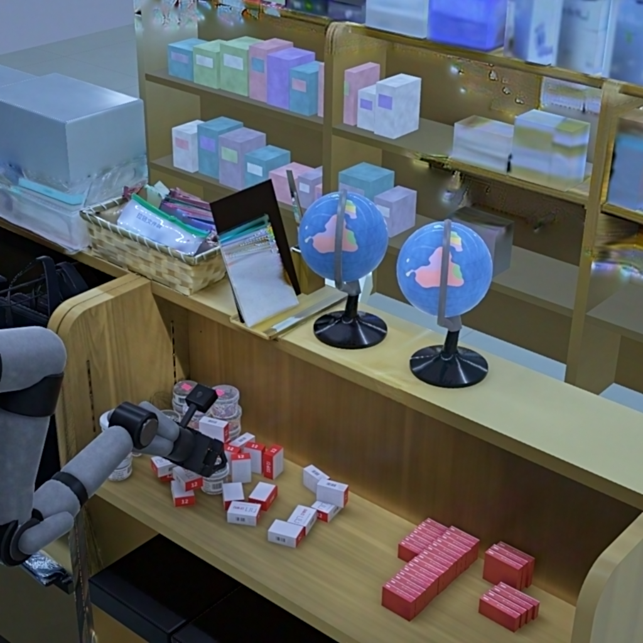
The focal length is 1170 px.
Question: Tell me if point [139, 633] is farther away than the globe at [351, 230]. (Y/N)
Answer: Y

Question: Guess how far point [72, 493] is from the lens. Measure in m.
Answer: Approximately 1.73 m

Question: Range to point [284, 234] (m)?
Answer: Approximately 2.04 m

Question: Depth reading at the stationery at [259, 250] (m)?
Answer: Approximately 1.98 m

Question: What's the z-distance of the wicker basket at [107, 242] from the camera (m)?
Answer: Approximately 2.18 m

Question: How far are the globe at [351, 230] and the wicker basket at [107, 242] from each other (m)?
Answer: Approximately 0.56 m

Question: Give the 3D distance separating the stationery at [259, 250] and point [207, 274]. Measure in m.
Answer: Approximately 0.14 m

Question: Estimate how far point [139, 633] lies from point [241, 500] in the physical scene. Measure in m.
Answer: Approximately 0.37 m

